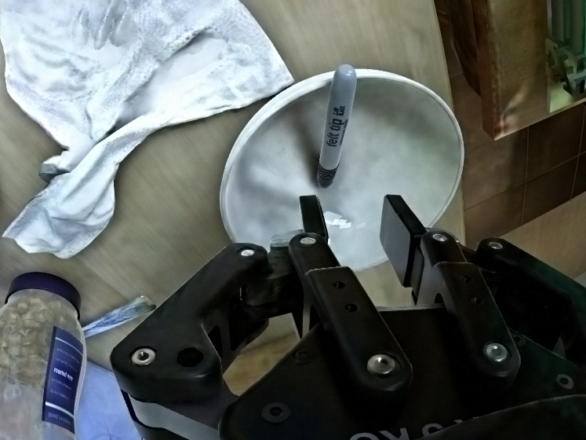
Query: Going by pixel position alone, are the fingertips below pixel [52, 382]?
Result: No.
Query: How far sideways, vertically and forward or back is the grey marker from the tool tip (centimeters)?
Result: Left by 0.1 cm, up by 1.7 cm and forward by 5.2 cm.
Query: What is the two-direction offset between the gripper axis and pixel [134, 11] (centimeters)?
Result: Left by 9.8 cm and up by 8.7 cm.
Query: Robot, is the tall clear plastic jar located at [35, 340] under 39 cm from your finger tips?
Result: Yes.
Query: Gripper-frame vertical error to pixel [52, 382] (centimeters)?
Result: Down by 12.4 cm.
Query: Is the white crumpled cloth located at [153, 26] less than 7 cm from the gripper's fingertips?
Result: No.
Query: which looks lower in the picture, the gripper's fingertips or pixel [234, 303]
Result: Pixel [234, 303].
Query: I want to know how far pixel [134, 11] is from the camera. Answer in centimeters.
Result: 16.7 cm.
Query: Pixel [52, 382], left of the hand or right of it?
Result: Left.
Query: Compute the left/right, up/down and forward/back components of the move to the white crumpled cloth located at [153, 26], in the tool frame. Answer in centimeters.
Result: Left by 9.0 cm, up by 7.9 cm and forward by 5.0 cm.
